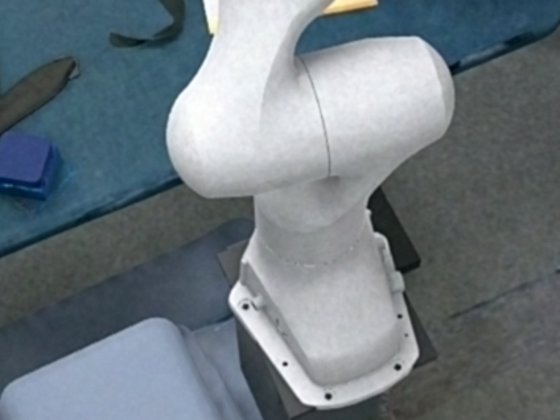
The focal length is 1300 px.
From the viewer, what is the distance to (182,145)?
1095 mm

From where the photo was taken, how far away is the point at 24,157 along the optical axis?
1.47 meters

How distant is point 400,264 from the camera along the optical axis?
226.8 cm

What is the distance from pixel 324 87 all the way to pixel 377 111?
0.161ft

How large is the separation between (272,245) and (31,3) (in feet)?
1.78

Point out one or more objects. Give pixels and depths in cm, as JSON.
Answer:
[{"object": "blue box", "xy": [13, 159], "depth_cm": 146.9}]

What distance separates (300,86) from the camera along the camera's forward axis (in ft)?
3.58

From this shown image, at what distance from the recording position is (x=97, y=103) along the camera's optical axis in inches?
61.05

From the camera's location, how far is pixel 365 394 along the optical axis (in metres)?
1.37

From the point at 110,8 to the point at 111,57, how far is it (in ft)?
0.24

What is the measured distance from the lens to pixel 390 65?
1.10 m

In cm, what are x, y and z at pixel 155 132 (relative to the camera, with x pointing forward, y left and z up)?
(153.1, 14.7, 9.1)

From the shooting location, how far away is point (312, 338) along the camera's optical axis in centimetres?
132.6

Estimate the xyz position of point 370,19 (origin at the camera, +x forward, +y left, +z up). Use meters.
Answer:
(1.602, -0.112, 0.237)
